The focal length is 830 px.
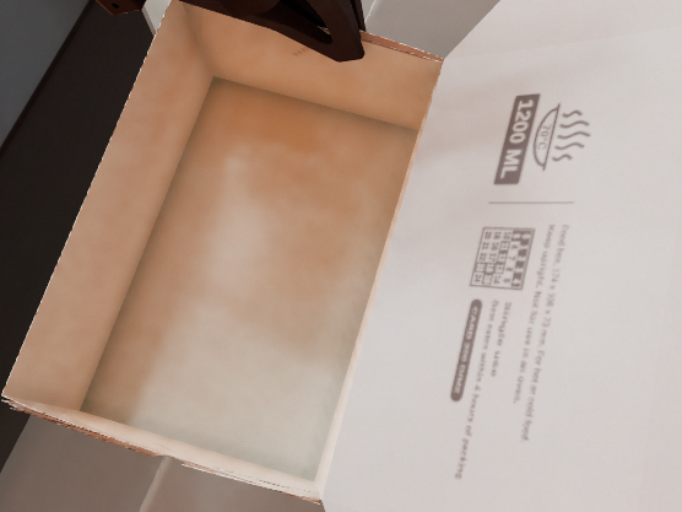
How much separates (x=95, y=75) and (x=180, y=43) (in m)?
0.19

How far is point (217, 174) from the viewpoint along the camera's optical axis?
1.296 ft

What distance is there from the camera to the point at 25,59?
48.5 centimetres

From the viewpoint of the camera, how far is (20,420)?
2.036ft

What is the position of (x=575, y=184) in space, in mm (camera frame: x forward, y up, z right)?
(270, 24, 78)

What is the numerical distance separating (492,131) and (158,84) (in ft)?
0.48

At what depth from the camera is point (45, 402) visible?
0.33m

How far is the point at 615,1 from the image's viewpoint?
287 millimetres

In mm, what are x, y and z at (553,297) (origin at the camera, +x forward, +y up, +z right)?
(262, -13, 68)

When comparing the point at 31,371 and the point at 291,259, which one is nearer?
the point at 31,371

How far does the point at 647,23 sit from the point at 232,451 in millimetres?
238

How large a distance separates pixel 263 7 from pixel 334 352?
16.5 cm

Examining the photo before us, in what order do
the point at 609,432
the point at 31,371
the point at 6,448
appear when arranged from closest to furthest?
1. the point at 609,432
2. the point at 31,371
3. the point at 6,448

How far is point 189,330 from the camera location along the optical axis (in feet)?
1.23

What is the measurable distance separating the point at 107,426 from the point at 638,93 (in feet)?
0.76

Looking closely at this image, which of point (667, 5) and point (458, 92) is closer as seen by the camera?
point (667, 5)

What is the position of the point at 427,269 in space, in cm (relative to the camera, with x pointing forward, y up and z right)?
(29.7, -0.5, 3.1)

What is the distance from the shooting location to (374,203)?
0.39 metres

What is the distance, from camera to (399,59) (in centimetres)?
34.1

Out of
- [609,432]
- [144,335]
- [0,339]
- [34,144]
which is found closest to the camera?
[609,432]

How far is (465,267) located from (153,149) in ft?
0.52

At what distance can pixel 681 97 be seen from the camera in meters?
0.26

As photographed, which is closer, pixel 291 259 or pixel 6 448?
pixel 291 259
